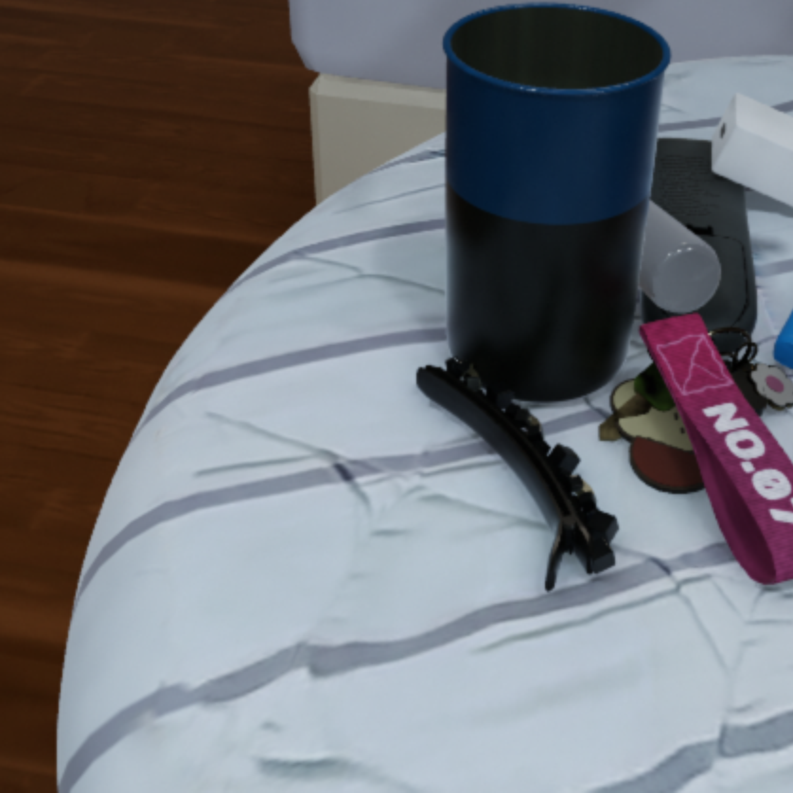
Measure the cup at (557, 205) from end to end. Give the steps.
Real span ≈ 12.9 cm
Endpoints: (557, 4), (557, 402)
Span in pixels = 402 - 4 = 398 px
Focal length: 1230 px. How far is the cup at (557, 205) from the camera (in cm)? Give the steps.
Distance = focal length × real span / span in pixels = 1230 × 12.9 / 398 = 39.9 cm
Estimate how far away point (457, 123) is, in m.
0.364
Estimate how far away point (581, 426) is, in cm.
40.3
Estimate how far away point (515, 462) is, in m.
0.374
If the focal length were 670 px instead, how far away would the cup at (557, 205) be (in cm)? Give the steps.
Distance = focal length × real span / span in pixels = 670 × 12.9 / 398 = 21.7 cm
